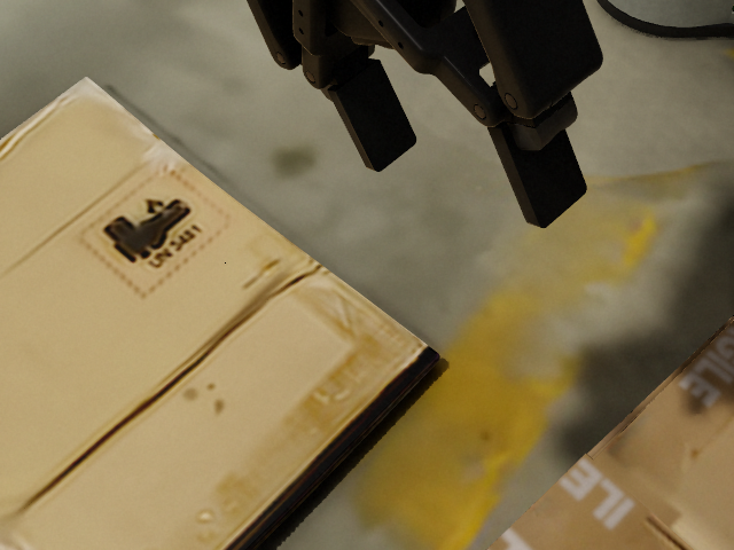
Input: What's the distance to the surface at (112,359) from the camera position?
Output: 70.0 cm
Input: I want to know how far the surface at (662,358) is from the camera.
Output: 68.8 cm
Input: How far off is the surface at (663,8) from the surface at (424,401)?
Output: 39.3 cm
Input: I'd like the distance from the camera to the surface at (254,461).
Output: 65.3 cm
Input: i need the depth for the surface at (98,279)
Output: 73.7 cm
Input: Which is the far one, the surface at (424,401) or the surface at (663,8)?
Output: the surface at (663,8)
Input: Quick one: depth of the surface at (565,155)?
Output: 30.3 cm
